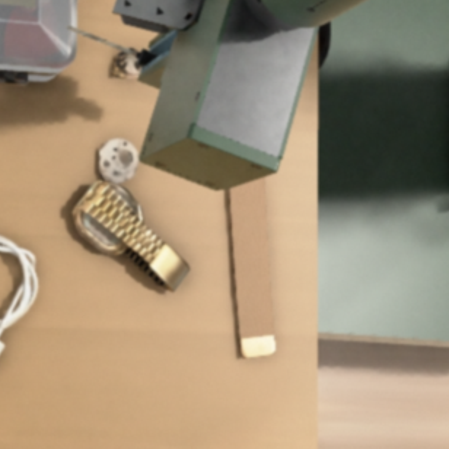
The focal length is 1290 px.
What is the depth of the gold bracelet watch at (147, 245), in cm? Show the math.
Actual span ≈ 7.6 cm
Edges: (82, 196), (186, 274)
Span in pixels = √((186 - 82)² + (274 - 196)²) = 130 px
Distance from the camera = focal length × actual span / span in pixels = 1290 × 7.6 / 130 = 75.4 cm
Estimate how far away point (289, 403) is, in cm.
76.4
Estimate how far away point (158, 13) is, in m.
0.604
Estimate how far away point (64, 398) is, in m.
0.718
